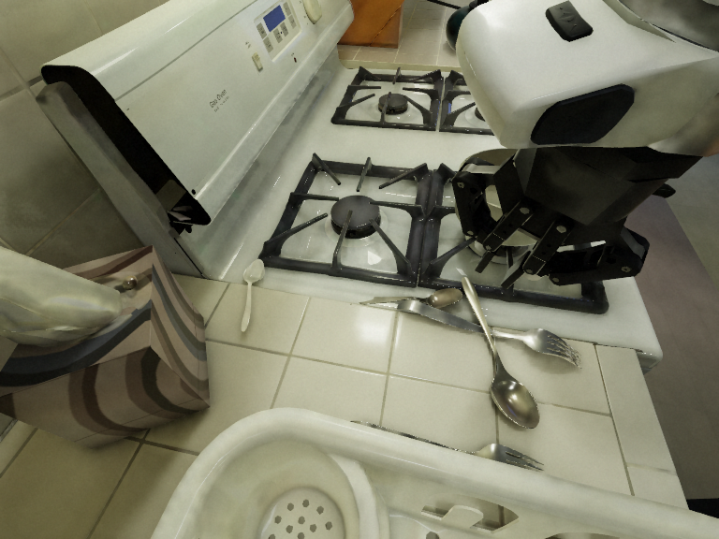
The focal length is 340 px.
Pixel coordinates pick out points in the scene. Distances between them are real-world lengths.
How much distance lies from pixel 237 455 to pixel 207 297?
25.7cm

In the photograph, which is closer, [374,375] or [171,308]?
[171,308]

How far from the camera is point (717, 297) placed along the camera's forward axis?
151.2 centimetres

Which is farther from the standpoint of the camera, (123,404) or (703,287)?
(703,287)

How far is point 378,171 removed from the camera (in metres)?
0.607

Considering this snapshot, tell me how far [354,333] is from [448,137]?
1.591 feet

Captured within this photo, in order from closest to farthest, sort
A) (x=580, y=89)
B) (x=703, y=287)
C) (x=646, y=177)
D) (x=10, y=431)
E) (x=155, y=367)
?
(x=580, y=89) < (x=646, y=177) < (x=155, y=367) < (x=10, y=431) < (x=703, y=287)

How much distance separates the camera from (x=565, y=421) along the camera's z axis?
1.078ft

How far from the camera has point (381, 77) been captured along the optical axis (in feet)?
2.842

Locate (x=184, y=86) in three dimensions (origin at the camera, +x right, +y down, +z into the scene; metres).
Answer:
(-0.179, -0.188, 0.345)

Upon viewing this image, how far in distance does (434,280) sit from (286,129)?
0.424 meters

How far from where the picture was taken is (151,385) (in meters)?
0.275

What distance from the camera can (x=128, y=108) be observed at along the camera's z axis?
11.38 inches

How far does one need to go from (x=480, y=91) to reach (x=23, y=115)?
397 mm

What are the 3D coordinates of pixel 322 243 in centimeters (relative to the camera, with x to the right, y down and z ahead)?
(-5.9, -4.1, 53.7)

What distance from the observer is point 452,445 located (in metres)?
0.316

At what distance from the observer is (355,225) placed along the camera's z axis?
518 mm

